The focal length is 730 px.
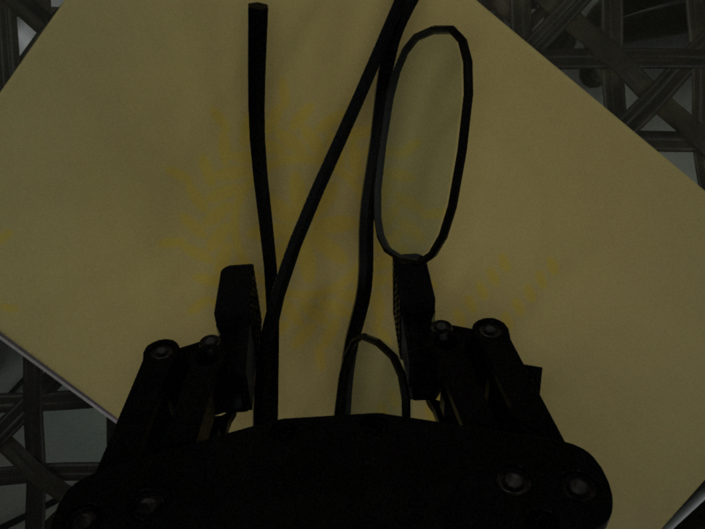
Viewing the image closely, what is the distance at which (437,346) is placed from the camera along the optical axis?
6.08 inches

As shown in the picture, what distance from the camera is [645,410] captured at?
209 millimetres

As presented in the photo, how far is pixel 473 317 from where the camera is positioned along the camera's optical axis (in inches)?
8.08

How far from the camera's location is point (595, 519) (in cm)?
11.3

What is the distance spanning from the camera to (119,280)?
0.203 metres

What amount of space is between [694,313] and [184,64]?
6.20 inches

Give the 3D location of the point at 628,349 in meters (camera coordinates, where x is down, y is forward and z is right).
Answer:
(0.024, 0.207, 0.078)

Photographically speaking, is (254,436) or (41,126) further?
(41,126)

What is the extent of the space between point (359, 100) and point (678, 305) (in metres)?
0.109

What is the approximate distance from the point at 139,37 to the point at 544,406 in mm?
141

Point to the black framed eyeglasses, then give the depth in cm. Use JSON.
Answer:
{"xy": [425, 125], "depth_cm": 15.6}

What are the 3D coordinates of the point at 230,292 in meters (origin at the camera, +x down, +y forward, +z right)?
(0.006, 0.167, -0.028)

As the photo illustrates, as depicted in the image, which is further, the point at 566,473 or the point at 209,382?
the point at 209,382

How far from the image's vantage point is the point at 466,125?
0.143m

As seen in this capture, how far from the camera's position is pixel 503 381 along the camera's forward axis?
0.141 meters

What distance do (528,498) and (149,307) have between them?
12.5cm

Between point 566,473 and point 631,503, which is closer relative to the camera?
point 566,473

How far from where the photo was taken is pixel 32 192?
200 mm
